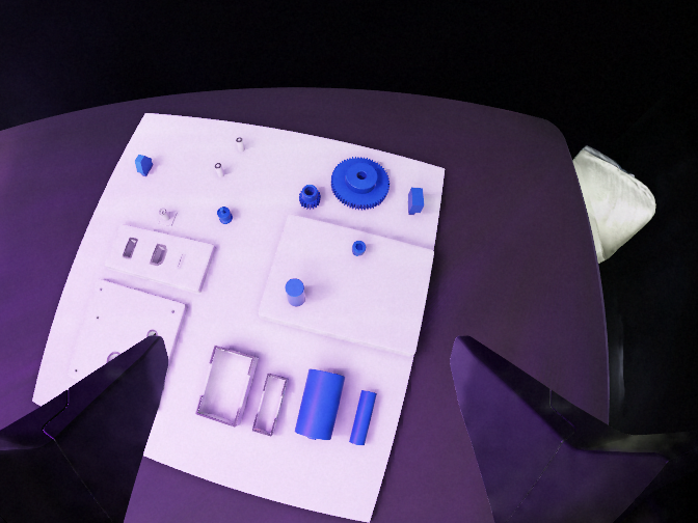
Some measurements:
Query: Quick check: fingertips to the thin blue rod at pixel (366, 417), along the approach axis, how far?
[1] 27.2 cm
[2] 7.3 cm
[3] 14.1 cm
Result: [3]
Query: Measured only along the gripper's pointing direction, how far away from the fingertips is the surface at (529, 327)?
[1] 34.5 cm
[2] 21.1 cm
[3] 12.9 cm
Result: [2]
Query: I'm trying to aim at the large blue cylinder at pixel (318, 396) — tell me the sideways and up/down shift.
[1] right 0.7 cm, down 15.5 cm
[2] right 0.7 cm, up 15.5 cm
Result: [1]
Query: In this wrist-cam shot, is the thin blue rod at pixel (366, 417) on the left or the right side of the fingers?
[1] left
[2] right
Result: [2]
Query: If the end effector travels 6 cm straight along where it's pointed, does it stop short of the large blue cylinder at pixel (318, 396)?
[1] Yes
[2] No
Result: [1]
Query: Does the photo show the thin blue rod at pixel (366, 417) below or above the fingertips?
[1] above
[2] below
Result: [2]
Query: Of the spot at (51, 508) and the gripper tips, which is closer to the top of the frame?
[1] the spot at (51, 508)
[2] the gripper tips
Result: [2]
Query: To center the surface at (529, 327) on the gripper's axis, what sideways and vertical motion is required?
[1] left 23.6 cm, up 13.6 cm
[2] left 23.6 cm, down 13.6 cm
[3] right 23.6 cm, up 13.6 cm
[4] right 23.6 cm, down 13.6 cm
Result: [4]
